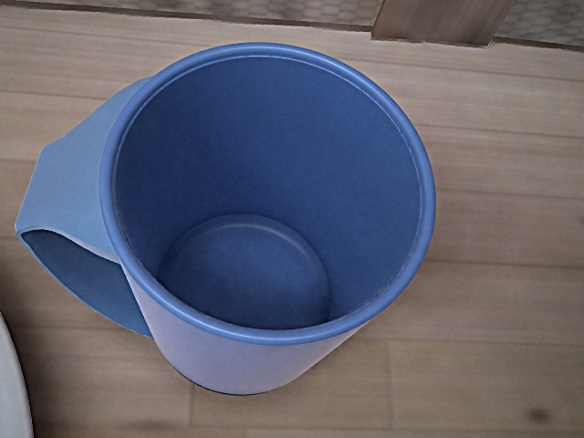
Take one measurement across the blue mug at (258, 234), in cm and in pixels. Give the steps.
Real size ≈ 7.9 cm
Endpoints: (136, 81), (343, 342)
Size in the image = √((343 − 136)² + (342 − 81)²) = 333 px
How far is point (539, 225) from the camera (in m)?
0.276
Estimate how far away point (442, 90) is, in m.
0.299
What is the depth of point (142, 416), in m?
0.221
